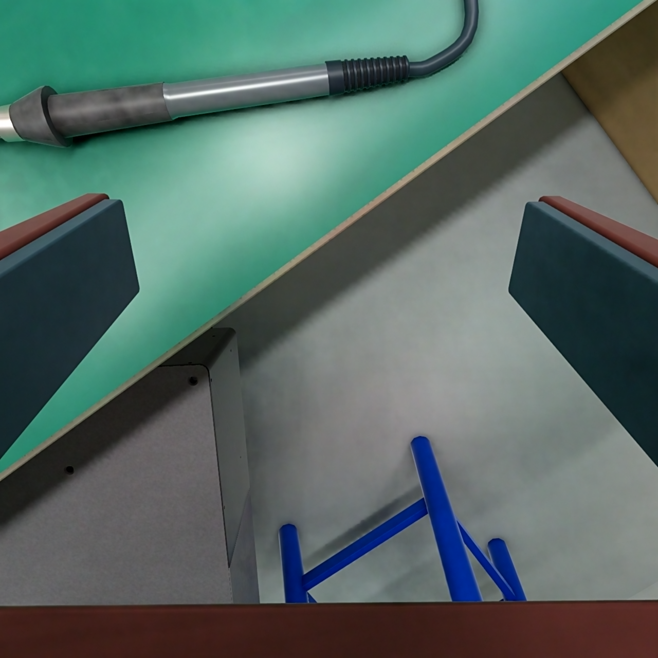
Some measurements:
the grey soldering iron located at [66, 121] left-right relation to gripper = left
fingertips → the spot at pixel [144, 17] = 13.5 centimetres
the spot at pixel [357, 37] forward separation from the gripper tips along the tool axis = 10.6 centimetres
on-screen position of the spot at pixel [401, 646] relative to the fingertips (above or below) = below
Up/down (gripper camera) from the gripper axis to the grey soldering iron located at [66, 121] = up
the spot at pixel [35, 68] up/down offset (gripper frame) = 3.3 centimetres up
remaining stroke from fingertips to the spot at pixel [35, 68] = 10.2 centimetres
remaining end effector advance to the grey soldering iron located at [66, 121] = 8.2 centimetres
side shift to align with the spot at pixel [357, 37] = 1.3 centimetres to the right
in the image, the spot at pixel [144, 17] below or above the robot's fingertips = above
